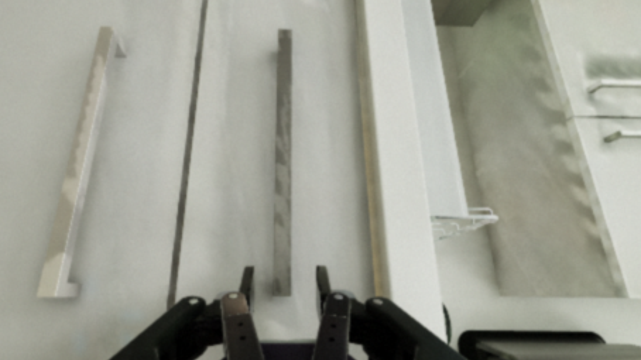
**Question:** quick q: the surface at (58, 273) farther from cam than the surface at (609, 349)?
**Answer:** No.

**Question:** What's the z-distance of the surface at (182, 257) from the camera? I need it in meters. Tell me briefly.
**Answer:** It's about 0.243 m away.

**Question:** Would you say the surface at (521, 61) lies more than 2 m from where the camera is?
**Answer:** No.

